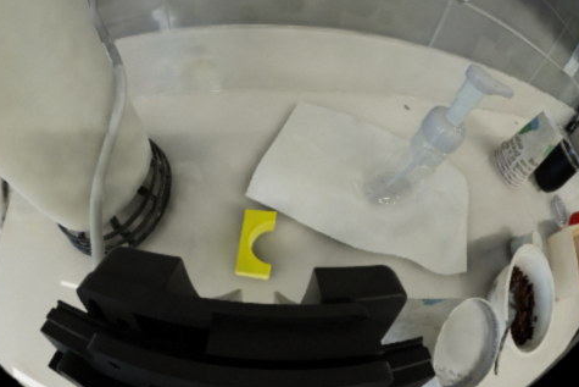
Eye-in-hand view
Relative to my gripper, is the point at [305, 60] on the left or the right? right
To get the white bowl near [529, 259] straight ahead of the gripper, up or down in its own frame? down
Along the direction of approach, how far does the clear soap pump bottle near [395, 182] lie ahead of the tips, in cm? 10.4
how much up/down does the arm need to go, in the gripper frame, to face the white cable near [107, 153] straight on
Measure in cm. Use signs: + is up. 9.2
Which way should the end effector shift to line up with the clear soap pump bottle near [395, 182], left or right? right
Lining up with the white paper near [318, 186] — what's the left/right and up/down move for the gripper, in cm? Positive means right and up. 5.9, 1.8
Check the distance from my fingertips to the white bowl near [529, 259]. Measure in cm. 37.7
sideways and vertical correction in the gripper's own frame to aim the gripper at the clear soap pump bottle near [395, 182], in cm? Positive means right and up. 13.6, 3.5
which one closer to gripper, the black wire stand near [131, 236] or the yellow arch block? yellow arch block
